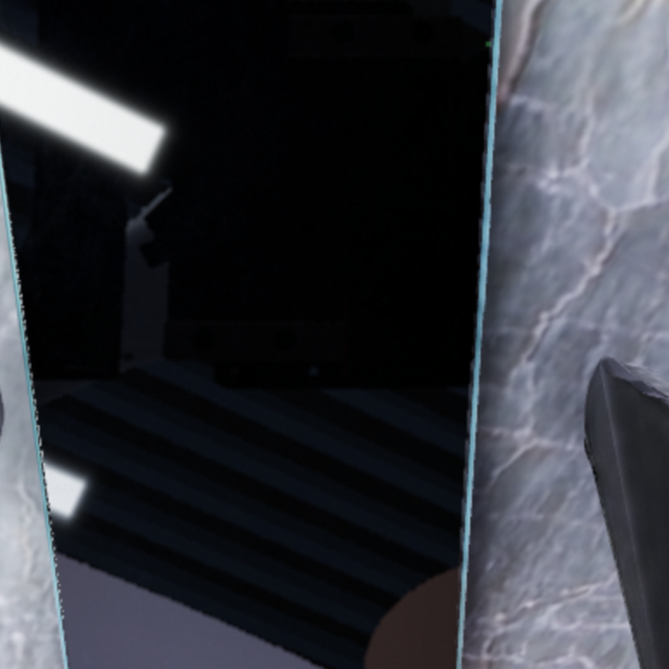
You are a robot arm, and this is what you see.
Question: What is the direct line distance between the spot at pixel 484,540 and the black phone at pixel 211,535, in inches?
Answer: 1.9 inches

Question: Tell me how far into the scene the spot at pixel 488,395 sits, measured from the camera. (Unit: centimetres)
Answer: 17.7 centimetres

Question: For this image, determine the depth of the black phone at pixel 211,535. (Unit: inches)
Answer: 6.9 inches

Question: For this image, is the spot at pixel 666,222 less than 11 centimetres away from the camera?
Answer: no

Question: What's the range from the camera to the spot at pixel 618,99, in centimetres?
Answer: 15.9 centimetres

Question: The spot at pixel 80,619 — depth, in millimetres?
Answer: 182 millimetres

